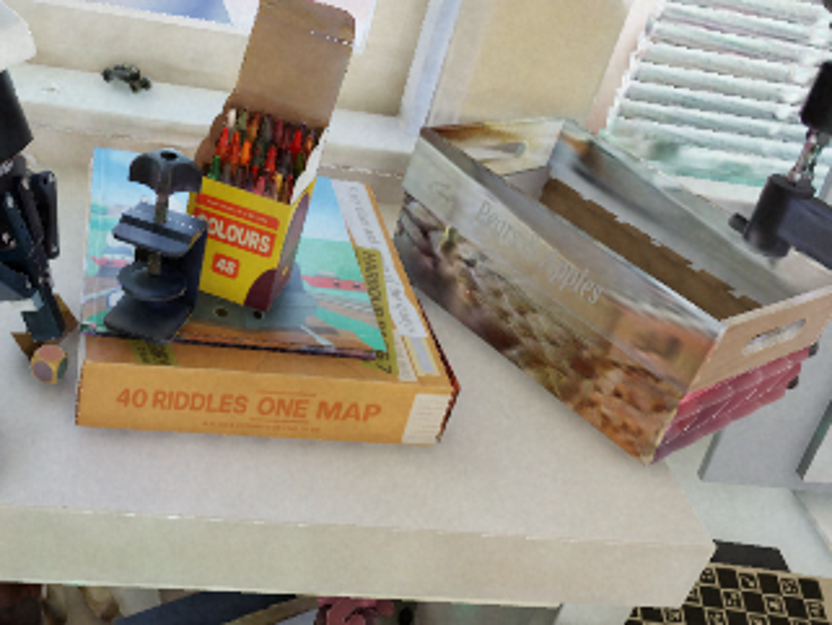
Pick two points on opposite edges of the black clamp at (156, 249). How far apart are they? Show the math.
Real size ≈ 12.1 cm
Edge pixels: (142, 339), (173, 151)
Size in pixels = √((173 − 142)² + (339 − 151)²) = 191 px
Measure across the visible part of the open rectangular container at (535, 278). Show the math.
Real size ≈ 35.5 cm
Edge pixels: (407, 173), (784, 396)
Size in pixels = √((784 − 407)² + (396 − 173)²) = 438 px
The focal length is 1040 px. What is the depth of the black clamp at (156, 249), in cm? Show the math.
Depth = focal length × real size / size in pixels = 1040 × 12.1 / 191 = 65.9 cm
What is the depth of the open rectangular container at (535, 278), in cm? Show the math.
Depth = focal length × real size / size in pixels = 1040 × 35.5 / 438 = 84.3 cm
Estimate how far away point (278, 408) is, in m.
0.695
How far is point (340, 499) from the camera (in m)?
0.674
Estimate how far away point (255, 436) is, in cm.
70.7
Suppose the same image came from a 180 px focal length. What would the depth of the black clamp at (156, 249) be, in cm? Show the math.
Depth = focal length × real size / size in pixels = 180 × 12.1 / 191 = 11.4 cm
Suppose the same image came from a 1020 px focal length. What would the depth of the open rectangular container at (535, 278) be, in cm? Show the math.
Depth = focal length × real size / size in pixels = 1020 × 35.5 / 438 = 82.7 cm
